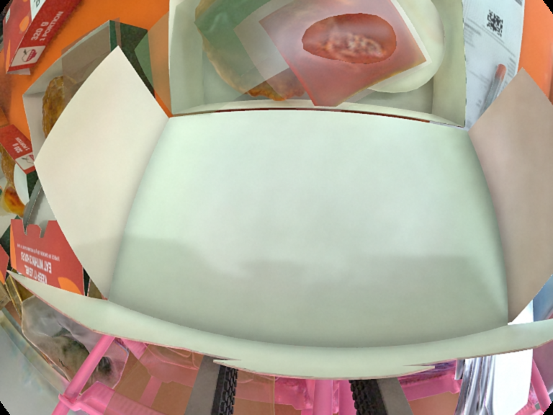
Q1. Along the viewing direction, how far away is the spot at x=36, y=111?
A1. 15.2 cm.

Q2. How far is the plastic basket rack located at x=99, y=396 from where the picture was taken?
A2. 14.4 cm.

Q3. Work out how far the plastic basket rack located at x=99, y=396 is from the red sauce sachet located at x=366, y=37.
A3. 39.2 cm.

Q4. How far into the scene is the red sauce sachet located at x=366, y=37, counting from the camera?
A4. 9.2 cm.

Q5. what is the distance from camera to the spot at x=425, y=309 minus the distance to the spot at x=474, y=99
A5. -5.7 cm.

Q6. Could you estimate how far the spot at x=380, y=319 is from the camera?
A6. 6.9 cm.

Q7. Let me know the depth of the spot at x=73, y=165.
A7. 6.6 cm.

